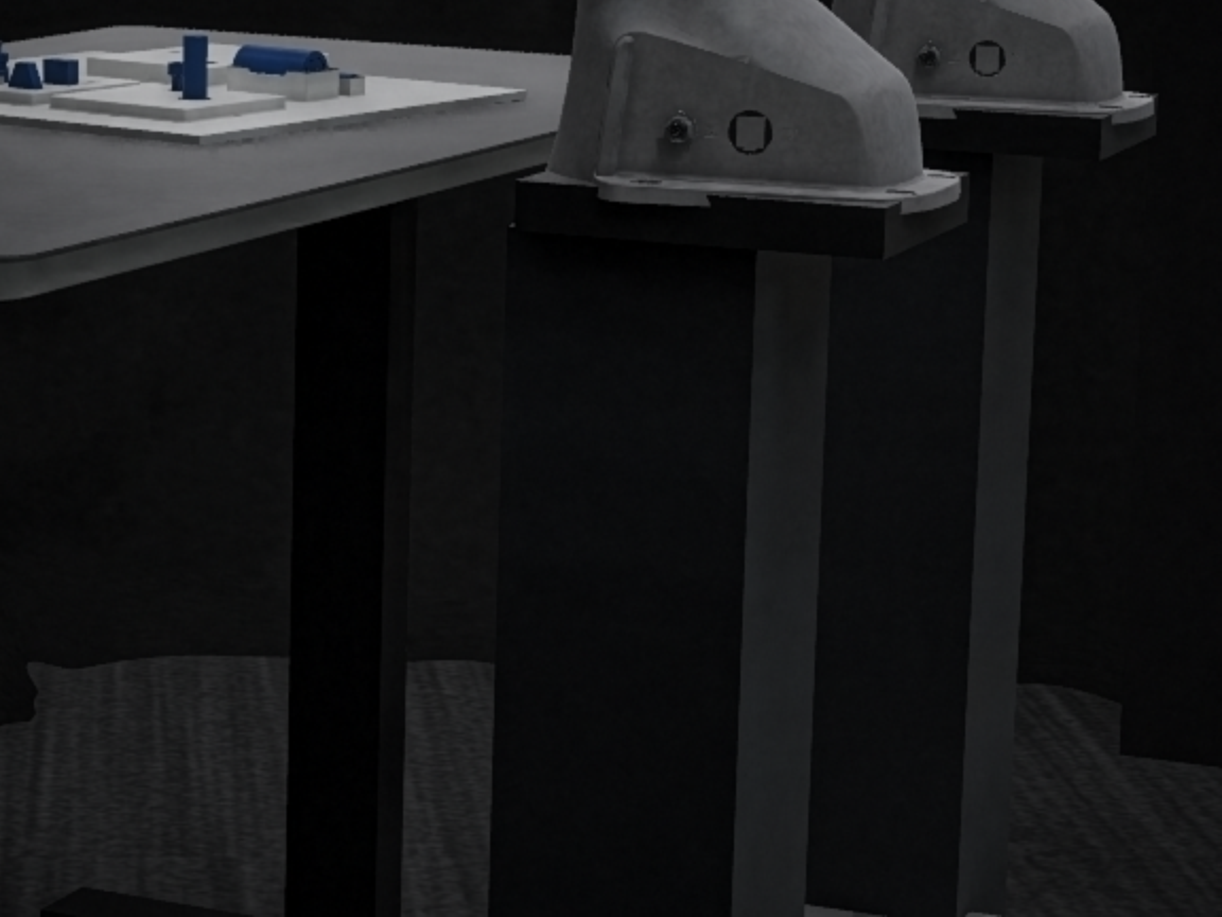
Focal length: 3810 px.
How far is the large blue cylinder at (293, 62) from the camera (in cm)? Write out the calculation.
Physical size: about 6.5 cm
Endpoints: (233, 57), (328, 65)
Size in the image = sqrt((328 - 233)^2 + (65 - 57)^2) = 95 px
Depth = focal length * physical size / size in the image = 3810 * 6.5 / 95 = 260.7 cm
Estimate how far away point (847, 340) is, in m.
2.50
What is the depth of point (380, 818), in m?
3.01
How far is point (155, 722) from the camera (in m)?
3.82
